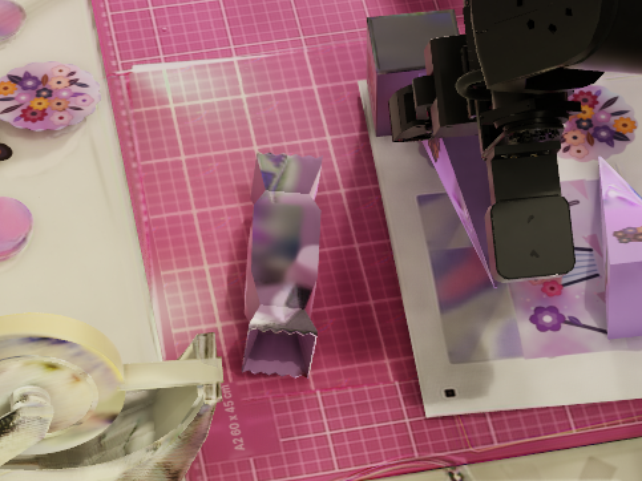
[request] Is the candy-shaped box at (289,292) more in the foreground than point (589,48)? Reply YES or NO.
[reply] NO
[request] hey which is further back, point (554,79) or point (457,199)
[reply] In this photo, of point (554,79) and point (457,199), the more distant one is point (457,199).
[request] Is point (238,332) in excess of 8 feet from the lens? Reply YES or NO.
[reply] NO
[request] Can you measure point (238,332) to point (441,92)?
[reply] distance from point (238,332) to point (441,92) is roughly 0.7 feet
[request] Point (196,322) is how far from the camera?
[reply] The distance from the camera to point (196,322) is 5.9 feet.
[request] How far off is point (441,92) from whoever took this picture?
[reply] The distance from the camera to point (441,92) is 5.5 feet.
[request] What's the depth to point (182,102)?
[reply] The camera is separated from point (182,102) by 6.3 feet.
